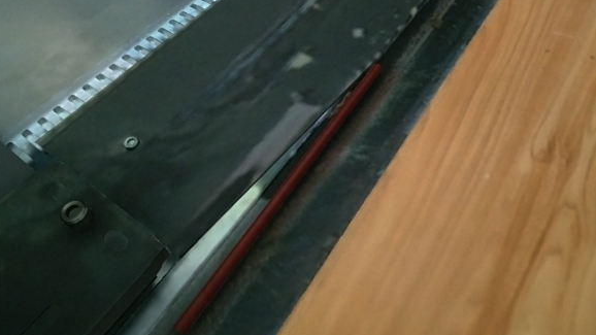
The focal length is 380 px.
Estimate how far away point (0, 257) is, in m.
0.140
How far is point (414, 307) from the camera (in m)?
0.146
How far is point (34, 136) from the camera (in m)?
0.204
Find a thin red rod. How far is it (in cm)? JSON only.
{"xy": [200, 298], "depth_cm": 15.0}
